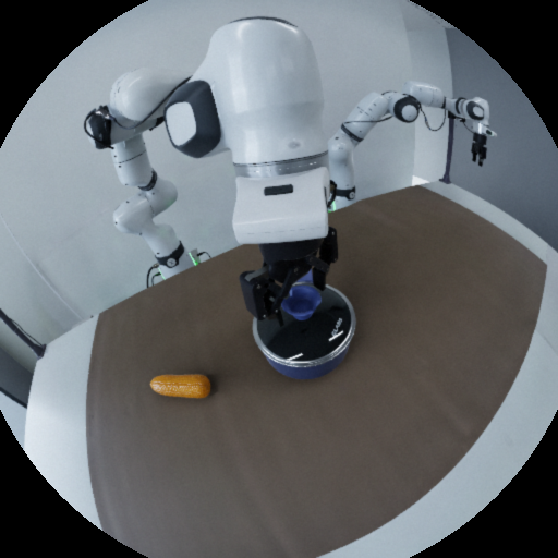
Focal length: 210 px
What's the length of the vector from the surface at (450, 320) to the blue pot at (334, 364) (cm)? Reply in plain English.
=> Straight-line distance, the surface at (450, 320) to the blue pot at (334, 364): 29.6 centimetres.
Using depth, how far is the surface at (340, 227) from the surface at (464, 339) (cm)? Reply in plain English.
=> The surface at (340, 227) and the surface at (464, 339) are 51.0 centimetres apart.
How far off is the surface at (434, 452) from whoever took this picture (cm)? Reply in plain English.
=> The estimated depth of the surface at (434, 452) from the camera is 18.9 centimetres.
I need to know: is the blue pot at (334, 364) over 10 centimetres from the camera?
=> Yes.
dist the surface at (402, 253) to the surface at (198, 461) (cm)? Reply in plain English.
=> As the crow flies, the surface at (402, 253) to the surface at (198, 461) is 68.9 centimetres.
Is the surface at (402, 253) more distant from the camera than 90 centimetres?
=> No.
